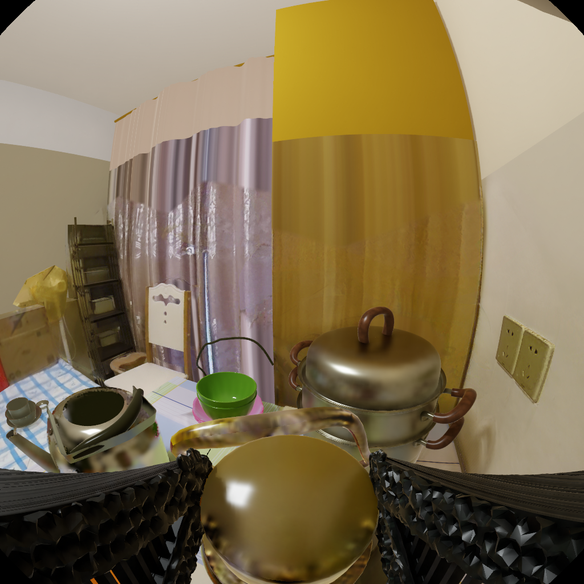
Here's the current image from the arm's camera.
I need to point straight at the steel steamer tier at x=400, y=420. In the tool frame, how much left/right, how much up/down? right: 162 mm, down: 122 mm
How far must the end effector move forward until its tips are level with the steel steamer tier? 284 mm
